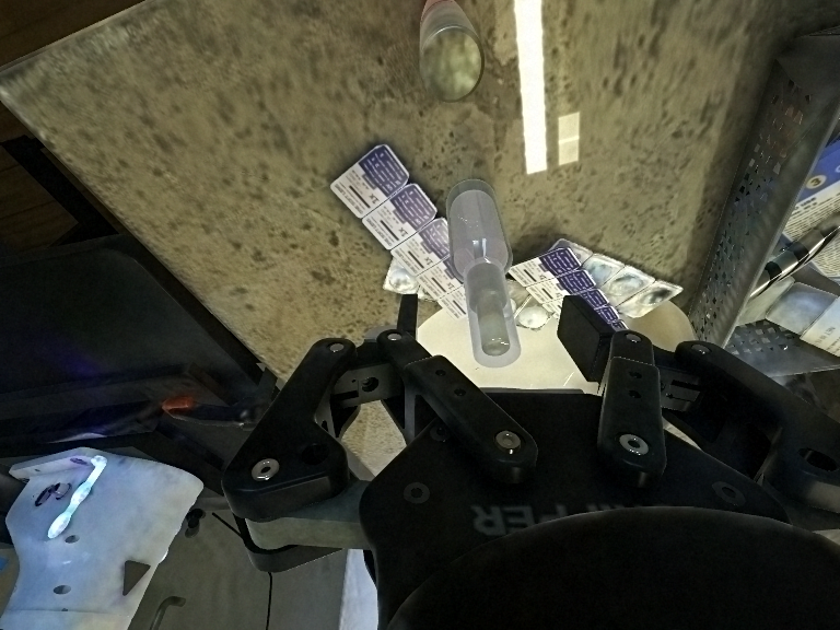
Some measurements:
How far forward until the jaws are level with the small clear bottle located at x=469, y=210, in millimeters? Roughly 53 mm ahead of the tips.
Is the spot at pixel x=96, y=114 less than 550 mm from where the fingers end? Yes.
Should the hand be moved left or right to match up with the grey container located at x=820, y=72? I'd say right.
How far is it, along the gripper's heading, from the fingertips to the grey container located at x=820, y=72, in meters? 0.031 m or so.
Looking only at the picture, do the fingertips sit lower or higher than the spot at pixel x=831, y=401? In the picture, the fingertips appear higher than the spot at pixel x=831, y=401.
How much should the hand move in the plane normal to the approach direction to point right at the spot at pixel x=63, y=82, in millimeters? Go 227 mm left and 100 mm up.
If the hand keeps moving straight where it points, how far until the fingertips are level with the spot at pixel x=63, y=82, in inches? Approximately 2.9 in.
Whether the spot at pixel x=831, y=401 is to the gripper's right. Yes.
